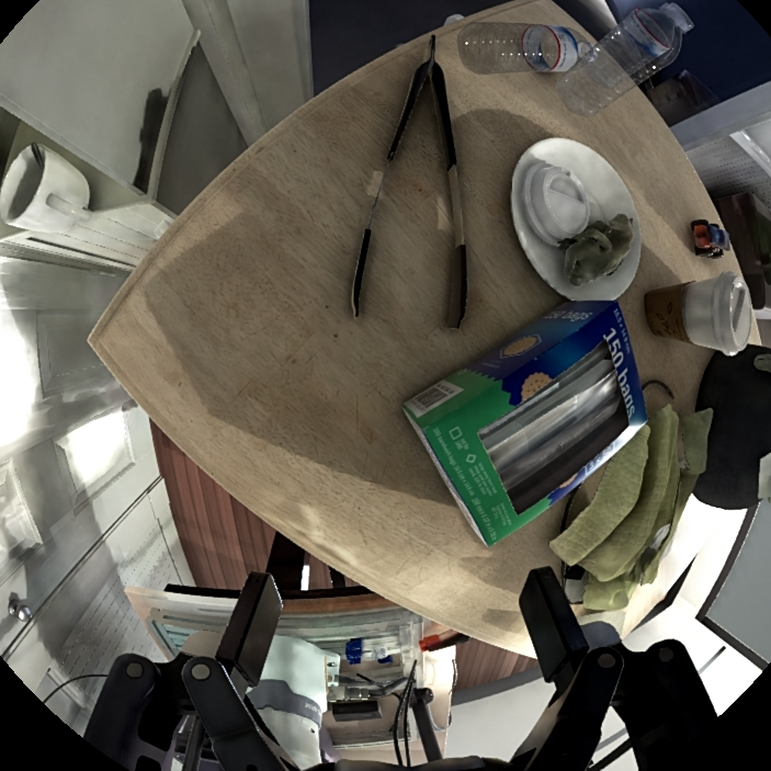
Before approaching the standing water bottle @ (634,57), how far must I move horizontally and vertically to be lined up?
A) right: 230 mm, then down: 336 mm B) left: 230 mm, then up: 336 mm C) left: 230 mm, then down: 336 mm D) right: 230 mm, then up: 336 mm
D
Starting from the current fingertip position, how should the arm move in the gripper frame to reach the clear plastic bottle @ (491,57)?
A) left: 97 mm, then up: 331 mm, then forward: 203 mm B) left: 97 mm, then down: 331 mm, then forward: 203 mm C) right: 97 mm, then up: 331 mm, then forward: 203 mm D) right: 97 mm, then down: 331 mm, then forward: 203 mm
C
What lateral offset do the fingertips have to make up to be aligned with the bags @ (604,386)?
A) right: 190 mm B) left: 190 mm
A
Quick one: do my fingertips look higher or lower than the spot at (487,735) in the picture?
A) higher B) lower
A
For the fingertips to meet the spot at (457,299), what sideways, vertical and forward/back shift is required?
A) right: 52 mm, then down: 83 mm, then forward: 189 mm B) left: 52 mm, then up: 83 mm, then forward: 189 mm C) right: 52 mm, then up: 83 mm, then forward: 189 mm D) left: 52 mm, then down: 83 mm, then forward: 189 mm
C
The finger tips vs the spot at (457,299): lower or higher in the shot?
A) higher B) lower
B
